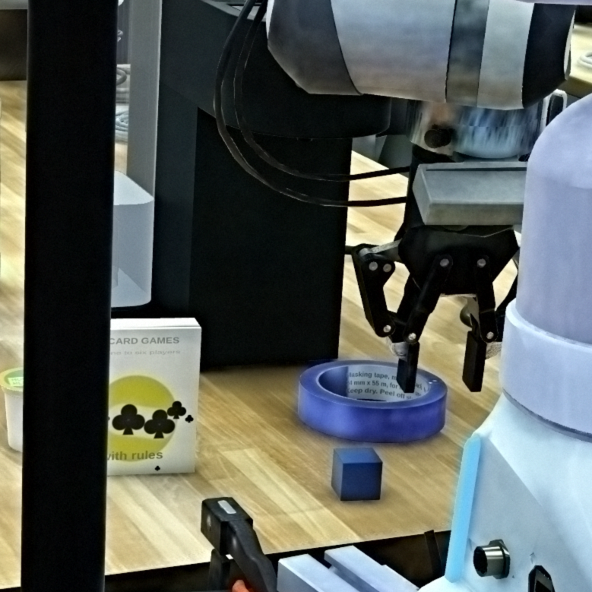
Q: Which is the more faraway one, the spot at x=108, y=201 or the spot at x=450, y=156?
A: The spot at x=450, y=156.
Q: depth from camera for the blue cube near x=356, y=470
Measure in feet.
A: 4.1 feet.
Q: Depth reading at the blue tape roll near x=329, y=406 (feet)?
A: 4.4 feet.
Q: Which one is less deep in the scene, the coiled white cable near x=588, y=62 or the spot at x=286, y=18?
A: The spot at x=286, y=18.
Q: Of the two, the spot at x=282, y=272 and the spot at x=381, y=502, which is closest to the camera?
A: The spot at x=381, y=502.
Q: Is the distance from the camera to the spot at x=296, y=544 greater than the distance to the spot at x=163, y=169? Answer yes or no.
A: No.
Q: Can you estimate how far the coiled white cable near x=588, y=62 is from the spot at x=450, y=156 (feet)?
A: 3.7 feet.
